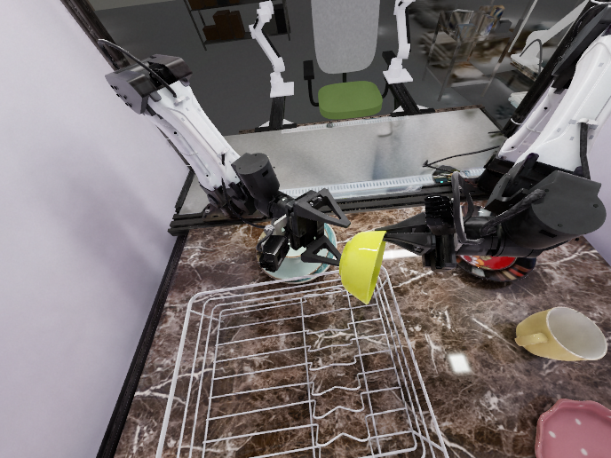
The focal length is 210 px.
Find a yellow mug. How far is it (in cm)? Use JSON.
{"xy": [559, 327], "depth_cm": 41.3}
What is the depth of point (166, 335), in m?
0.50
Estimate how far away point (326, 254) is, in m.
0.55
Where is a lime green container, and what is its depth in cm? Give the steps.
Location: (368, 258)
Opposite edges: (352, 295), (368, 231)
Size in the image = √((368 − 352)² + (295 − 231)²) = 66 px
Real size ≈ 9.5 cm
Distance = focal length × real size ÷ size in the image = 210 × 9.5 ÷ 66 = 30.2 cm
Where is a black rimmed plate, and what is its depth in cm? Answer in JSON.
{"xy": [511, 274], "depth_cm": 49.5}
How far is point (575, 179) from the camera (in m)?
0.21
